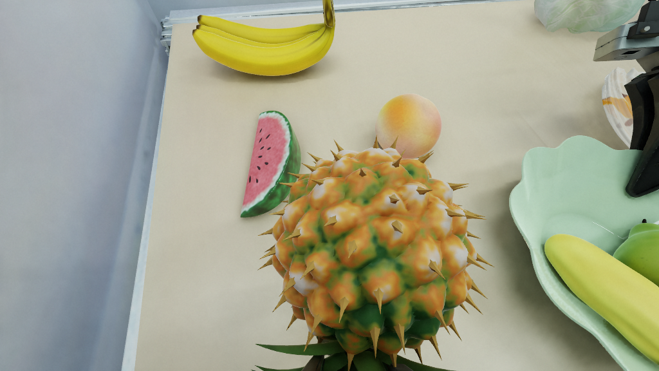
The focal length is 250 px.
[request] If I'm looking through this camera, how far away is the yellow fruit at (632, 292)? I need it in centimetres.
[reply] About 19.9 cm from the camera.
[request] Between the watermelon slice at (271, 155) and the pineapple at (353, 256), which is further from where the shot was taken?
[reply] The more distant is the watermelon slice.
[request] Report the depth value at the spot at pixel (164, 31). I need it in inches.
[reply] 18.7 in.
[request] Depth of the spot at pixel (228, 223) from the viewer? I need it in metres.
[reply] About 0.273 m.
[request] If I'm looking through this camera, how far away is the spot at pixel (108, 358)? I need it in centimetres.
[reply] Close to 26.0 cm.
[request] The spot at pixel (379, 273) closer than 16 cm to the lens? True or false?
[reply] true
